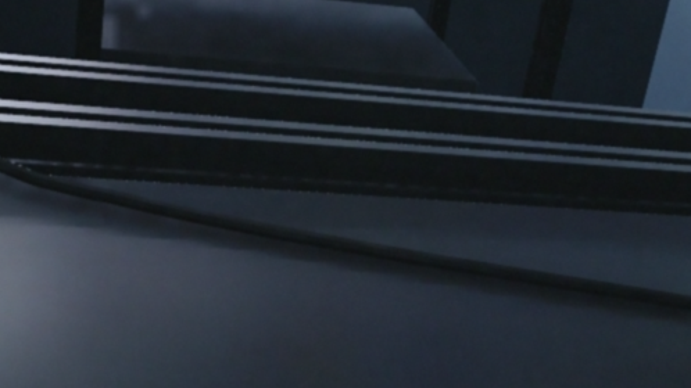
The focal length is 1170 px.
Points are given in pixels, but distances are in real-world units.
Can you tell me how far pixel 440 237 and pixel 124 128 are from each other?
153 millimetres

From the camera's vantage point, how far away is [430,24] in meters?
1.97

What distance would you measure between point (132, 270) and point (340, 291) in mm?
82

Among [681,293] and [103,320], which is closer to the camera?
[103,320]

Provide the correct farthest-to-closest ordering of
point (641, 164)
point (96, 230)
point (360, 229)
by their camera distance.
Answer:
point (641, 164) > point (360, 229) > point (96, 230)

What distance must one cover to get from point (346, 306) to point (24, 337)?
12.3cm

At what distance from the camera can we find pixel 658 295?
0.49 metres

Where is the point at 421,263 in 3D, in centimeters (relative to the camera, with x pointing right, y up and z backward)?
(3.2, -3.0, -49.3)

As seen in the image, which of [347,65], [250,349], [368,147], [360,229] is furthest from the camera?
[347,65]

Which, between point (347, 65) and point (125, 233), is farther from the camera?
point (347, 65)

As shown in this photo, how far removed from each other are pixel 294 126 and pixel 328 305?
14.2cm

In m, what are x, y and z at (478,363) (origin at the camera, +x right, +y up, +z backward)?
(0.049, -0.062, -0.427)

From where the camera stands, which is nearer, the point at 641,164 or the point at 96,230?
the point at 96,230

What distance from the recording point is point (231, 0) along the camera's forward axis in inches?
69.68

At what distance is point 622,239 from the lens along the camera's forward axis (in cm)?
55.7

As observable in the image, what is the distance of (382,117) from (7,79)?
195 millimetres

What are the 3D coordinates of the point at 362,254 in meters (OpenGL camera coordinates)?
(0.007, -0.026, -0.494)

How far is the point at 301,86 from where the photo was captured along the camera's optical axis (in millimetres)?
636

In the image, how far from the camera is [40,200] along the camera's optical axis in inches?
19.81

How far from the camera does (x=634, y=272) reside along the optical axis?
0.52 meters

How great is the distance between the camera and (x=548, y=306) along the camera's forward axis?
47.9cm

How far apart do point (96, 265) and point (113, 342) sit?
0.06 m

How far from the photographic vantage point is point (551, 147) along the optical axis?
59.8cm
